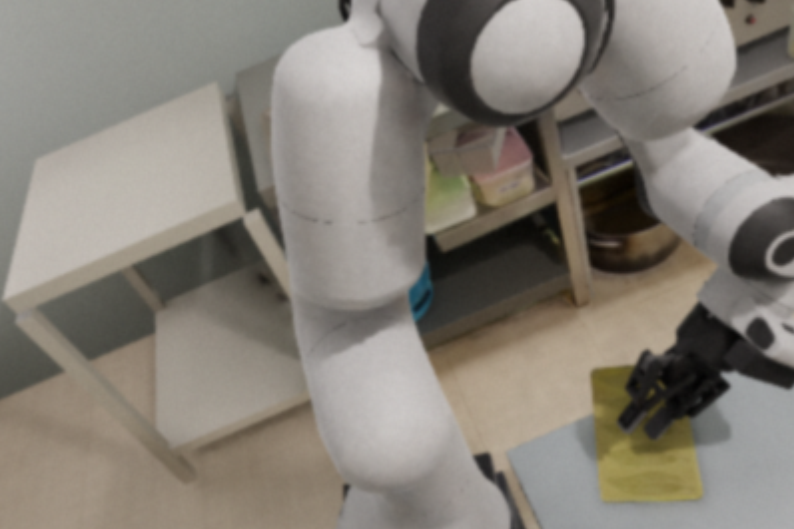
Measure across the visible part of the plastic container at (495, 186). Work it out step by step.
Actual size ≈ 14.3 cm
Opposite edges: (479, 193), (532, 173)
Size in pixels = √((532 − 479)² + (193 − 173)²) = 57 px
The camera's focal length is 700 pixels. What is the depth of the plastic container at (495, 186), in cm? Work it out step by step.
Depth = focal length × actual size / size in pixels = 700 × 14.3 / 57 = 175.6 cm
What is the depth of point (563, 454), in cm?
91.3
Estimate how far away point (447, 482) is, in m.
0.716
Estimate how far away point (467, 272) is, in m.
2.122
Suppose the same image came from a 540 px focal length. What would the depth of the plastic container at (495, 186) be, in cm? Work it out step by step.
Depth = focal length × actual size / size in pixels = 540 × 14.3 / 57 = 135.5 cm
